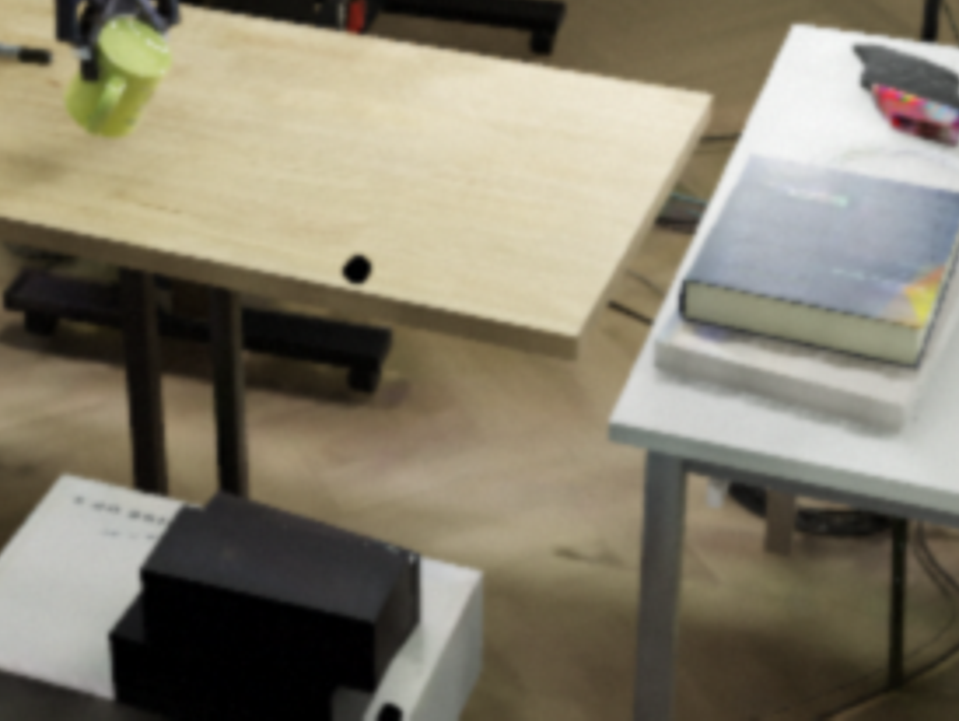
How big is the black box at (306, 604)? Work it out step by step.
Physical span ≈ 22.3 cm
Edges: (143, 567), (409, 628)
Span in the image = √((409 − 143)² + (628 − 567)²) = 273 px
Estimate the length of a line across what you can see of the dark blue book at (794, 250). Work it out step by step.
Physical span ≈ 22.0 cm
Edges: (707, 232), (948, 283)
Span in the image = √((948 − 707)² + (283 − 232)²) = 246 px
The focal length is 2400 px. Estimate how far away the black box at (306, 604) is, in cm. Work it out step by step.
Depth = focal length × physical span ÷ span in the image = 2400 × 22.3 ÷ 273 = 196.0 cm
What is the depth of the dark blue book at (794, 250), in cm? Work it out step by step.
Depth = focal length × physical span ÷ span in the image = 2400 × 22.0 ÷ 246 = 214.6 cm
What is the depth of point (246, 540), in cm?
197.3
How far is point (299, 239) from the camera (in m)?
2.415
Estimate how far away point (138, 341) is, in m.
2.667
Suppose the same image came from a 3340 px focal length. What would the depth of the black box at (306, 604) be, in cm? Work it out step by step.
Depth = focal length × physical span ÷ span in the image = 3340 × 22.3 ÷ 273 = 272.8 cm
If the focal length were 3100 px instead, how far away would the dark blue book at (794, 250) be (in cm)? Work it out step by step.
Depth = focal length × physical span ÷ span in the image = 3100 × 22.0 ÷ 246 = 277.2 cm
